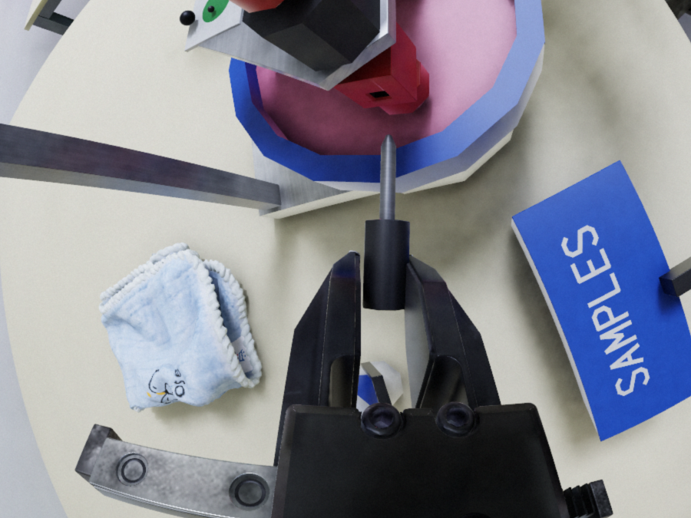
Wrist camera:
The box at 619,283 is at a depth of 129 millimetres.
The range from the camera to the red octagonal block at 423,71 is 129 millimetres.
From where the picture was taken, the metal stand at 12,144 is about 85 millimetres away.
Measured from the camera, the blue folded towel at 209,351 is 238 millimetres away.
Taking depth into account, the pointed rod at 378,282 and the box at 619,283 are 109 millimetres apart.
